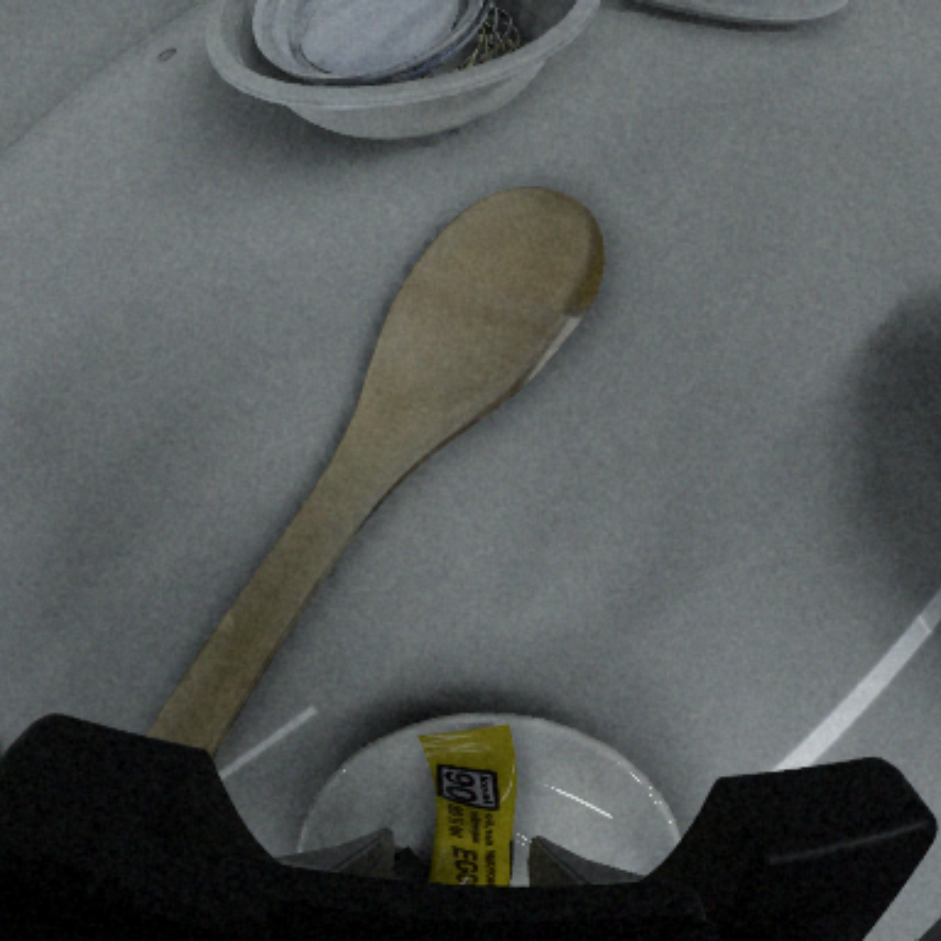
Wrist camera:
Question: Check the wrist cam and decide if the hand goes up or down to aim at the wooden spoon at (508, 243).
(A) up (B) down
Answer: (A)

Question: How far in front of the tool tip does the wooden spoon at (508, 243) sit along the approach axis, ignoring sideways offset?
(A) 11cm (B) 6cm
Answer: (A)

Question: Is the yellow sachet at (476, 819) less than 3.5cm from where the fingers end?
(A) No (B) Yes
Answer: (B)

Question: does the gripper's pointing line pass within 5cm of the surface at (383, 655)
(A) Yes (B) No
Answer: (A)

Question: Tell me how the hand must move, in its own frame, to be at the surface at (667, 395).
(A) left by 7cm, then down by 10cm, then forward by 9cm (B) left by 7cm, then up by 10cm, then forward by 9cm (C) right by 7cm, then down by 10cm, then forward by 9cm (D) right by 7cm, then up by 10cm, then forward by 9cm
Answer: (D)

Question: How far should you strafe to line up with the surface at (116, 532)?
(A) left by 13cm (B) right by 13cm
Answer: (A)

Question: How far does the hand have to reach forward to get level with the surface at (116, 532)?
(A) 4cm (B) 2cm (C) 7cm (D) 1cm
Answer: (C)

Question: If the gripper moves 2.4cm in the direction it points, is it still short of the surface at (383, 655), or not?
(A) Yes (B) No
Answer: (A)

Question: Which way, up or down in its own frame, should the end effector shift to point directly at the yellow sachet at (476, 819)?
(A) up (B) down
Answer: (B)

